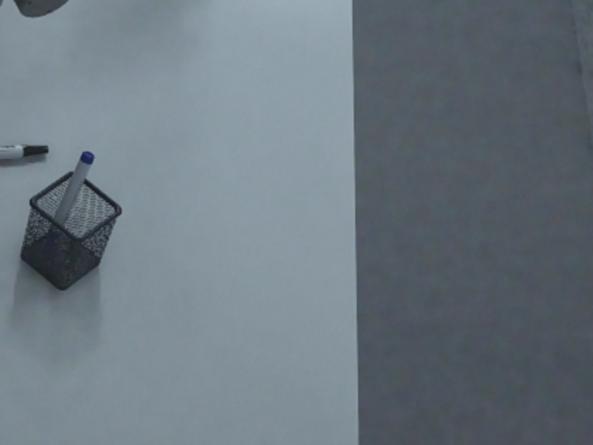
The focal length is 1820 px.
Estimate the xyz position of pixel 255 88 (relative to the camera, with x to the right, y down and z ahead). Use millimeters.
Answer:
(-53, -173, 2354)

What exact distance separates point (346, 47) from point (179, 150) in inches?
13.39

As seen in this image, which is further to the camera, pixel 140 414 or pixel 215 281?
pixel 215 281

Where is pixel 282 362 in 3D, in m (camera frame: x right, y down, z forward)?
(-0.016, 0.157, 2.065)

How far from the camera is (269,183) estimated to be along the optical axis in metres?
2.247

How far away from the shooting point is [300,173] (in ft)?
7.461

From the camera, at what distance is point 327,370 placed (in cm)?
207.6

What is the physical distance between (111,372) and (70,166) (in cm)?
30.1

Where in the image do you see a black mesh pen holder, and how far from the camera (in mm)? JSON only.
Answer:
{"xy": [77, 257], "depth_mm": 1998}

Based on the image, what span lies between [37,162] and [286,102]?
0.363m

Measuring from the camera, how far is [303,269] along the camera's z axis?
2168mm

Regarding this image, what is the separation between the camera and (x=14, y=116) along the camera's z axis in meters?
2.197

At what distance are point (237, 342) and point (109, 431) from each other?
0.669 ft

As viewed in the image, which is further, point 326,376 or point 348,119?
point 348,119

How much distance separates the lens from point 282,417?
79.25 inches

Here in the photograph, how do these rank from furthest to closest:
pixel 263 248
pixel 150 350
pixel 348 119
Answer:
pixel 348 119 → pixel 263 248 → pixel 150 350

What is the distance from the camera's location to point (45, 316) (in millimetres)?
2010

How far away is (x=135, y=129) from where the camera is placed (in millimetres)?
2242
